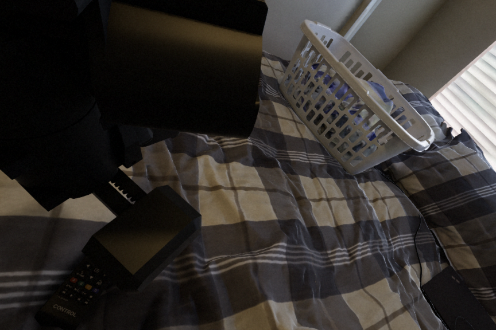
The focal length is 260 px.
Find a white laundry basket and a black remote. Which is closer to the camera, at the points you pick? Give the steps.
White laundry basket: at (377, 157), depth ≈ 84.7 cm
Black remote: at (76, 305), depth ≈ 29.9 cm
Comparison: 29.9 < 84.7
Closer to the camera: black remote
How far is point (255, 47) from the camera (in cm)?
10.3
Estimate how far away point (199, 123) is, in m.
0.11
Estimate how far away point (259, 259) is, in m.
0.43
